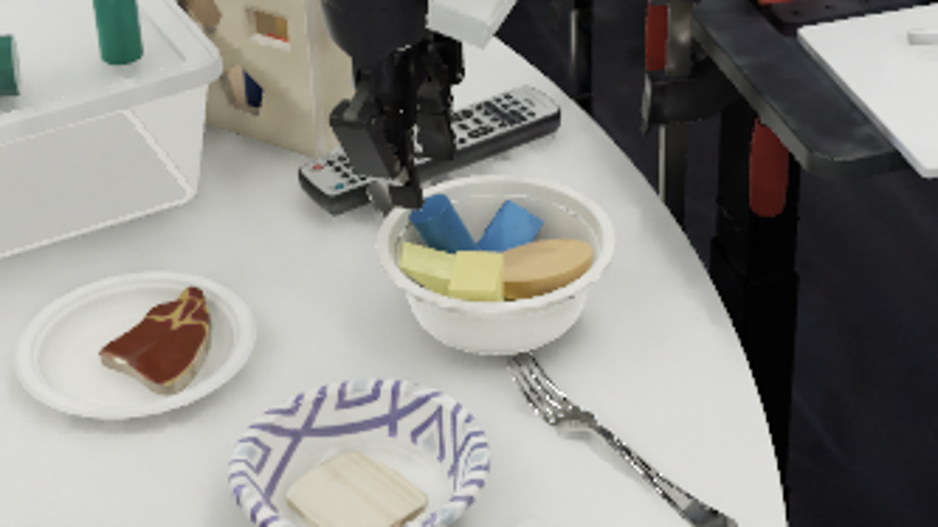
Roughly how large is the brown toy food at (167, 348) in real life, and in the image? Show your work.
Actual size: about 6.6 cm
Edge pixels: (131, 377), (210, 315)
Size in the image = sqrt((210 - 131)^2 + (377 - 315)^2) = 100 px
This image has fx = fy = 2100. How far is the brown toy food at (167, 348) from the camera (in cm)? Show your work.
Depth = focal length * actual size / size in the image = 2100 * 6.6 / 100 = 138.6 cm
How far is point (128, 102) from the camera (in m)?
1.414
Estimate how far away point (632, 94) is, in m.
3.100
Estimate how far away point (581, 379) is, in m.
1.331
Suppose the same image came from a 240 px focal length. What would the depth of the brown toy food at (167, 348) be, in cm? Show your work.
Depth = focal length * actual size / size in the image = 240 * 6.6 / 100 = 15.8 cm
